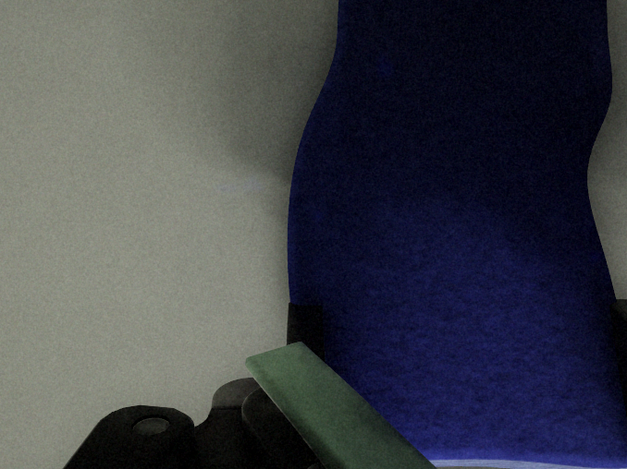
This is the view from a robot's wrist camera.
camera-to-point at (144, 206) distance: 194 mm.
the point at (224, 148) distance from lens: 200 mm.
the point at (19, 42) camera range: 212 mm.
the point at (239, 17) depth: 214 mm.
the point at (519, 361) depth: 153 mm.
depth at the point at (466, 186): 166 mm.
